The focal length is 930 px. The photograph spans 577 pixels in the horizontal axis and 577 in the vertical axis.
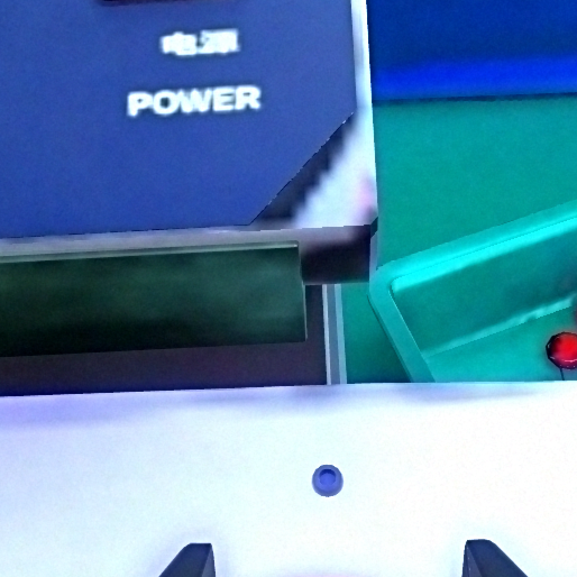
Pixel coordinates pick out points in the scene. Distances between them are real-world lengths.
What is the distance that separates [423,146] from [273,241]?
0.388 meters

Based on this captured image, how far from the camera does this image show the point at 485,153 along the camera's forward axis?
0.510 m

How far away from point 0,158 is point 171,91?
2.8 cm

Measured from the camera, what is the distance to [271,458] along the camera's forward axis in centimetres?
12.7

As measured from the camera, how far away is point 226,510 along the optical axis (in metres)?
0.123

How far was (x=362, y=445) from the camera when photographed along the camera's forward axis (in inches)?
5.00

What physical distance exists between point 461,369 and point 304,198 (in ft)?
1.000

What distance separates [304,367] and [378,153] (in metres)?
0.323

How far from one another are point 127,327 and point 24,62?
0.045 metres

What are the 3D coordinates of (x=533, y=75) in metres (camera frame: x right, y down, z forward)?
(0.135, -0.116, 0.518)

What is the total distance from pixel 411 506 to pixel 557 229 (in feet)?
1.000

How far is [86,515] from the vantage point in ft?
0.405

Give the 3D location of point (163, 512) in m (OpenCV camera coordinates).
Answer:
(-0.017, 0.030, 0.123)

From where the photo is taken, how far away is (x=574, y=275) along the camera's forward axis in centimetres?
43.0

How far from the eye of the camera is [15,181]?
142 millimetres

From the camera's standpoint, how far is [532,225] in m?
0.401

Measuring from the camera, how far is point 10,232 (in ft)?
0.462

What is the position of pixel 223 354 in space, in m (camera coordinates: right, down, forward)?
(-0.014, 0.015, 0.204)

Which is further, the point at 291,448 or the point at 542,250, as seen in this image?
the point at 542,250
